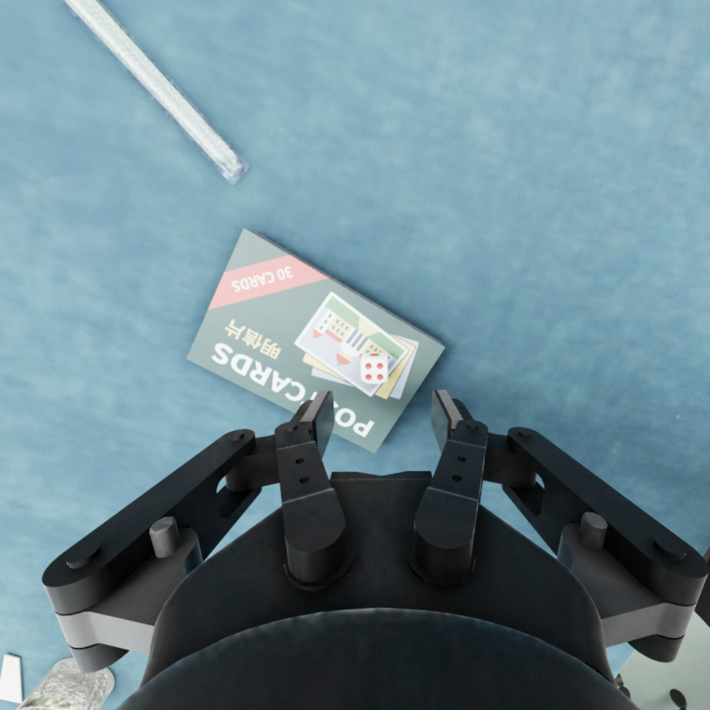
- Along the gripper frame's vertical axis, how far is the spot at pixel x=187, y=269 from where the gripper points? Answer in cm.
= up 7.4
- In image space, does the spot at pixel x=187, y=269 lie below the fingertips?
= no
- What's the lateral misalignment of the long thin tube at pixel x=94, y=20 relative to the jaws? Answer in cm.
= left 15.4
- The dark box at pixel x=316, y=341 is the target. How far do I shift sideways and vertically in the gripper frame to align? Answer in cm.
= left 4.4, up 2.8
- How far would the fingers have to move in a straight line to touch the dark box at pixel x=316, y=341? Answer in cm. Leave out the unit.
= 6.7
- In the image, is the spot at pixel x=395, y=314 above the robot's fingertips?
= yes
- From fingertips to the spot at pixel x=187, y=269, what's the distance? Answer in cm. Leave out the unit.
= 16.2
